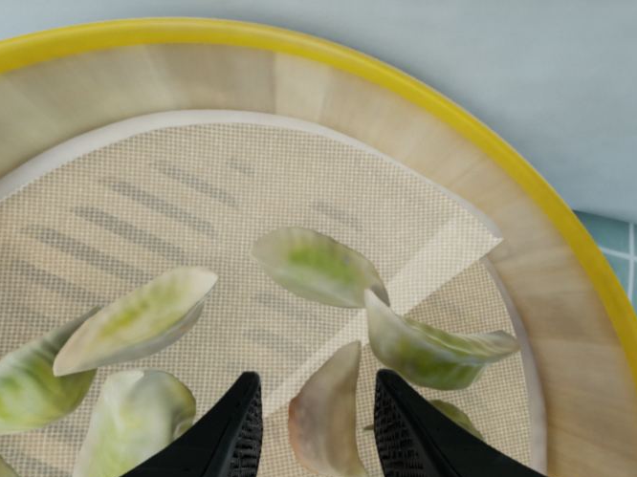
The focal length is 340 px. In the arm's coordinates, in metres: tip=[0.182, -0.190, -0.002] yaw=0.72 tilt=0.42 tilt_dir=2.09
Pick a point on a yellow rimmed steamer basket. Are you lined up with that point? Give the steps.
Yellow rimmed steamer basket: at (23, 108)
Spot straight below the gripper: (312, 387)
Error right in the image ≈ -0.088 m
Error up in the image ≈ 0.088 m
Image right, in the arm's axes = (cos(yaw), sin(yaw)) = (cos(0.72), sin(0.72)) = (0.752, 0.659)
Image up, in the arm's axes = (-sin(yaw), cos(yaw)) = (-0.659, 0.752)
Move = error right · image right + error up · image up = -0.088 · (0.752, 0.659) + 0.088 · (-0.659, 0.752) = (-0.124, 0.008) m
Target = tip + move = (0.182, -0.190) + (-0.124, 0.008) = (0.058, -0.182) m
Length of the move = √((-0.124)² + 0.008²) = 0.124 m
Lined up (within 0.02 m)? 0.124 ≥ 0.02, so no
